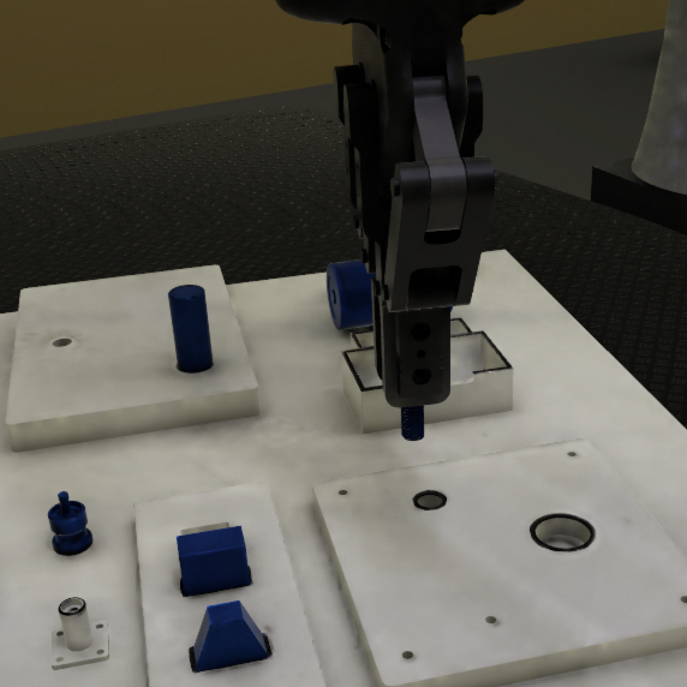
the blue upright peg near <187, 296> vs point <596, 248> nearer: the blue upright peg near <187, 296>
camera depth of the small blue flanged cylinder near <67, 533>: 380 mm
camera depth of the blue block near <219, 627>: 310 mm
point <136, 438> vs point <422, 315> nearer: point <422, 315>
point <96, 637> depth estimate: 341 mm
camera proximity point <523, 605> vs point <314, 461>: point <523, 605>
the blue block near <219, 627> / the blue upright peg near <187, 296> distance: 188 mm
